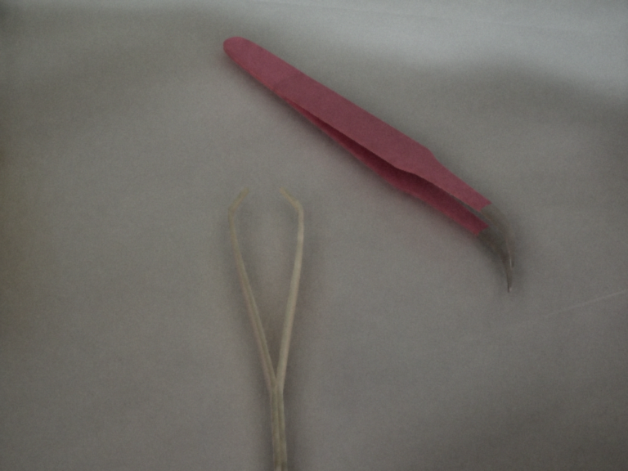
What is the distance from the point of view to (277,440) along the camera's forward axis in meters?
0.232

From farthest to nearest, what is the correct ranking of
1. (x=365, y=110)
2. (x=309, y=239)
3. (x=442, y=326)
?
1. (x=365, y=110)
2. (x=309, y=239)
3. (x=442, y=326)

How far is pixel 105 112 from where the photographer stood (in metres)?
0.322

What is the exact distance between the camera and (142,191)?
0.978 feet

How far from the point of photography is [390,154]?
0.297m

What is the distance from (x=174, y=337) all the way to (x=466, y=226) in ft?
0.234

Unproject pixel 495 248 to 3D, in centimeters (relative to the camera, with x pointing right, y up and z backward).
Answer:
(4.0, -0.3, -28.0)

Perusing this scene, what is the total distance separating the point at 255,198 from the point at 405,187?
35 mm

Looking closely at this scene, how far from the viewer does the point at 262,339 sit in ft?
0.825

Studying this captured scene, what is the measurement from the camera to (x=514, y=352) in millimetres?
260

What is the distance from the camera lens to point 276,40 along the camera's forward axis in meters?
0.349

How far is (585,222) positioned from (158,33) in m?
0.131

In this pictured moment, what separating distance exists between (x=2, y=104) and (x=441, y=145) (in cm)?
11.1

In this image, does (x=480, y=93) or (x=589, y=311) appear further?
(x=480, y=93)

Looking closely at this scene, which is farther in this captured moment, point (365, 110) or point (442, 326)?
point (365, 110)

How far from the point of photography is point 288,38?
1.149 ft

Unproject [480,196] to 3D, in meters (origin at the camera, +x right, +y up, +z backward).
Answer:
(0.037, 0.009, -0.284)

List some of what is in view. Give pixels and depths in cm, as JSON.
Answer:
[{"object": "pink tweezers", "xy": [315, 97], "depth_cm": 31.9}, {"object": "beige tweezers", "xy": [274, 396], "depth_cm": 24.0}]
